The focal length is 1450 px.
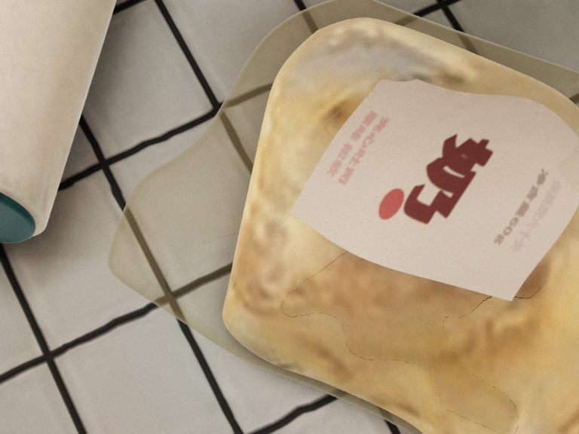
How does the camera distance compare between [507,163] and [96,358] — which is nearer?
[507,163]

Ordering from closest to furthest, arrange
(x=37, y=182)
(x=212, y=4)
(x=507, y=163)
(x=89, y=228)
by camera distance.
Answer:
(x=507, y=163) < (x=37, y=182) < (x=89, y=228) < (x=212, y=4)

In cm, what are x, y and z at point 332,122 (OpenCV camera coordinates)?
(1.1, -2.5, 38.6)

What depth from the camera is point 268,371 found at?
40.3 cm

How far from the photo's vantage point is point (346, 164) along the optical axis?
0.371 meters

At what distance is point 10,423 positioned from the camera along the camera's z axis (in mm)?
402

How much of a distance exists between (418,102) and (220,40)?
89mm

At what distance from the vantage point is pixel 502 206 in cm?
36.6

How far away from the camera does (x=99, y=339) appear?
0.410 metres

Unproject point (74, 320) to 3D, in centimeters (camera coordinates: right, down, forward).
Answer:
(-6.1, 2.9, 41.3)

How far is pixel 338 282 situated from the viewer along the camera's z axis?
376 mm

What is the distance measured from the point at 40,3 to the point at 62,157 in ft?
0.142

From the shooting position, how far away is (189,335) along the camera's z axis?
408 millimetres

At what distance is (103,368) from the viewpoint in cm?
40.7

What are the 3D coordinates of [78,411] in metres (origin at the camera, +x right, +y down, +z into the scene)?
(-0.059, 0.054, 0.402)

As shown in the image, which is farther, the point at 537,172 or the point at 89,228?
the point at 89,228

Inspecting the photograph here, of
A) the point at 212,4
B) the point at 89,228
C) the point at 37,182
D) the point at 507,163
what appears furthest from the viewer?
the point at 212,4

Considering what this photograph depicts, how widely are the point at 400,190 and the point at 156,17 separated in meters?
0.123

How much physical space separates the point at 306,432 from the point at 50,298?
0.084 m

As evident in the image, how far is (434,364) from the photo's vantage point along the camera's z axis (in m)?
0.369

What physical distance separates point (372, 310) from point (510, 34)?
111 mm

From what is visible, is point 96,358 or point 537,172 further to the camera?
point 96,358
